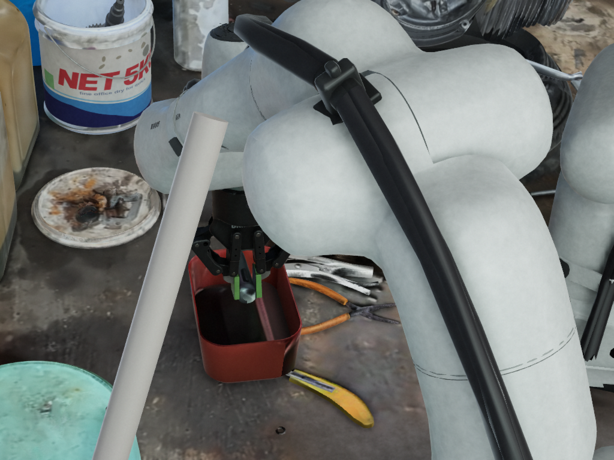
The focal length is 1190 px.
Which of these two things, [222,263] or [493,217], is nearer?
[493,217]

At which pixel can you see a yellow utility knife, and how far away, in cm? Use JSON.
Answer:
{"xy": [306, 379], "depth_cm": 147.4}

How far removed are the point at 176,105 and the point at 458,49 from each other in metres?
0.33

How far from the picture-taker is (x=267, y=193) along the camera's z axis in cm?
77.8

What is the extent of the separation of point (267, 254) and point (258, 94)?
0.51 metres

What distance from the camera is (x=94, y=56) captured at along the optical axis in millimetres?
1825

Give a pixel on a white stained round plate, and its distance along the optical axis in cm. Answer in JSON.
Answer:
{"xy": [103, 191], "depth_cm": 178.1}

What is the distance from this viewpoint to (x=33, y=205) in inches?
68.41

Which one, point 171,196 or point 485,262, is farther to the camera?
point 485,262

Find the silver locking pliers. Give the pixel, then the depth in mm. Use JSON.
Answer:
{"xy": [331, 272], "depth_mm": 1646}

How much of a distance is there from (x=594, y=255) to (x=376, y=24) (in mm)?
653

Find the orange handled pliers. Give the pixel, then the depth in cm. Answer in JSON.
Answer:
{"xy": [336, 296], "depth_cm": 159.9}

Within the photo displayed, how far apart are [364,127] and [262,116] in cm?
21.4

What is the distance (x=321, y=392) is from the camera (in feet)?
4.79

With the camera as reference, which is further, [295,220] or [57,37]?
[57,37]

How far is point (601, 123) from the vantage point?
1.26 metres

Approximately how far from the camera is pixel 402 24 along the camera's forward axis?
1771 millimetres

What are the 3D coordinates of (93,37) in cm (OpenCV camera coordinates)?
(-32.3, -29.2, 180.2)

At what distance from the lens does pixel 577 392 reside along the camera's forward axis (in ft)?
2.51

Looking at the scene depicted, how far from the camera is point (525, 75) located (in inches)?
31.79

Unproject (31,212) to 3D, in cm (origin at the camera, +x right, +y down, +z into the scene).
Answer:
(-40.1, -2.5, 173.1)
